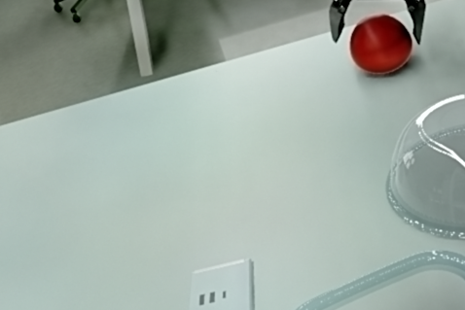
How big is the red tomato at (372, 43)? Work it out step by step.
Physical size: about 7.5 cm
Opposite edges: (349, 43), (412, 43)
Size in pixels = 412 - 349 = 63 px
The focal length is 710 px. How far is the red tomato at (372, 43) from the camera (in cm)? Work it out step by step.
Depth = focal length * physical size / size in pixels = 710 * 7.5 / 63 = 84.5 cm
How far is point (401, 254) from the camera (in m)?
0.60
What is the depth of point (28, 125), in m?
1.07
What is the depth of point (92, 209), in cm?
81.7
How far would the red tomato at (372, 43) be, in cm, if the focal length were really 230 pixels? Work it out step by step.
Depth = focal length * physical size / size in pixels = 230 * 7.5 / 63 = 27.4 cm
